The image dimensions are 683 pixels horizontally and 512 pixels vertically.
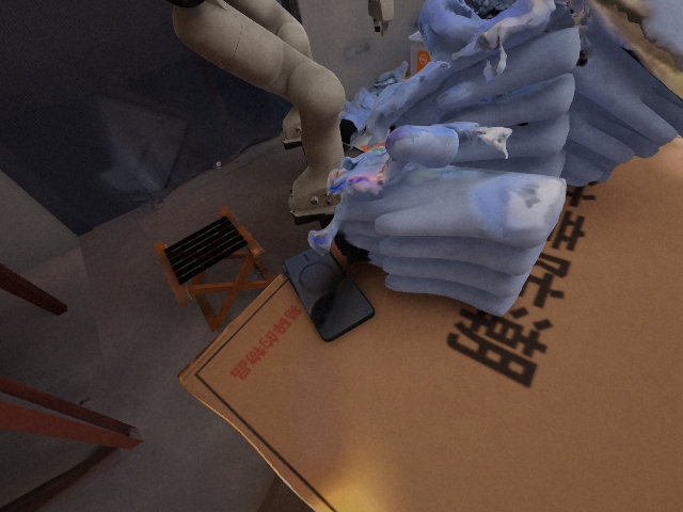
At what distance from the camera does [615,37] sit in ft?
1.13

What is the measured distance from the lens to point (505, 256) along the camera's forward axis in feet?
0.91

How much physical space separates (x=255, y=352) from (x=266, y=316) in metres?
0.05

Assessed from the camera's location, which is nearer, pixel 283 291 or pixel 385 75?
pixel 283 291

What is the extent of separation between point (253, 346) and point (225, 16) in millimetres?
602

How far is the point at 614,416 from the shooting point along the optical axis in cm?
26.9

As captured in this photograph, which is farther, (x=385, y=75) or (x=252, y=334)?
(x=385, y=75)

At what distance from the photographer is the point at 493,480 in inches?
9.93

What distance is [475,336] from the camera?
0.34m

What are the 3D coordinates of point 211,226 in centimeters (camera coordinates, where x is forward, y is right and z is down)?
(97.3, -42.0, -9.5)

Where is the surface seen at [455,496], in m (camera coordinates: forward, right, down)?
(0.249, 0.094, 0.199)

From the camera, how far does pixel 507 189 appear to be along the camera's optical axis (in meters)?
0.27

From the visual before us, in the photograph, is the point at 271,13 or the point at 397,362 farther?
the point at 271,13

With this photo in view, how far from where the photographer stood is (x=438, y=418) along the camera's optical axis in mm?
289

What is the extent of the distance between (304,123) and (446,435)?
70.3cm

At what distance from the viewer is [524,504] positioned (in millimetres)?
240
